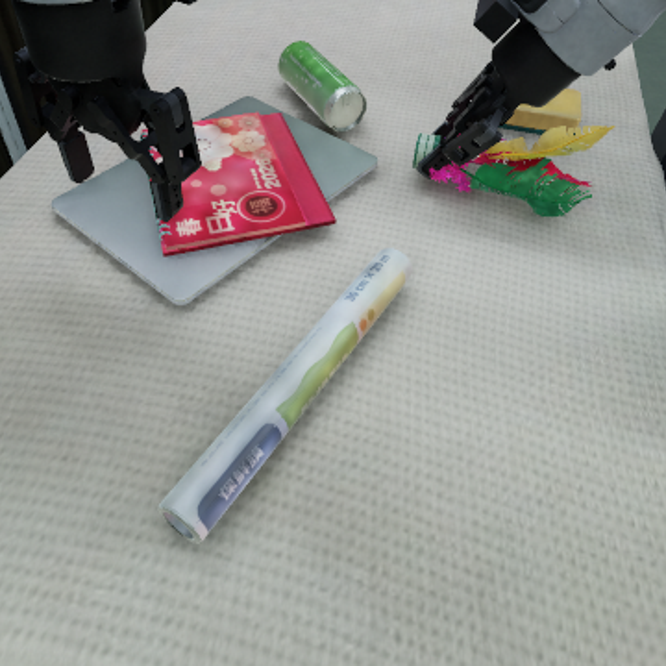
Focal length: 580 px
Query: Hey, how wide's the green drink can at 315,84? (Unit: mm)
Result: 54 mm
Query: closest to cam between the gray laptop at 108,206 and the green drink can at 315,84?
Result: the gray laptop
